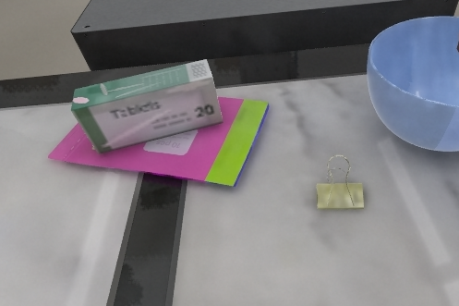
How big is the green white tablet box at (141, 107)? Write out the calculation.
Physical size ≈ 13.1 cm
Edge pixels: (78, 123), (215, 89)
Apparent size = sqrt((215 - 78)^2 + (123 - 89)^2) = 141 px
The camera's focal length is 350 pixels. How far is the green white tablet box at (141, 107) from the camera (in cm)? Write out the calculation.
Distance = focal length * physical size / apparent size = 350 * 13.1 / 141 = 32.5 cm
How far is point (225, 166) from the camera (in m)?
0.328
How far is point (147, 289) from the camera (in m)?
0.263
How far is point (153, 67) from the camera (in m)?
0.471
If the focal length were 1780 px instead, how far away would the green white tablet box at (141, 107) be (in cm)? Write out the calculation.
Distance = focal length * physical size / apparent size = 1780 * 13.1 / 141 = 165.4 cm
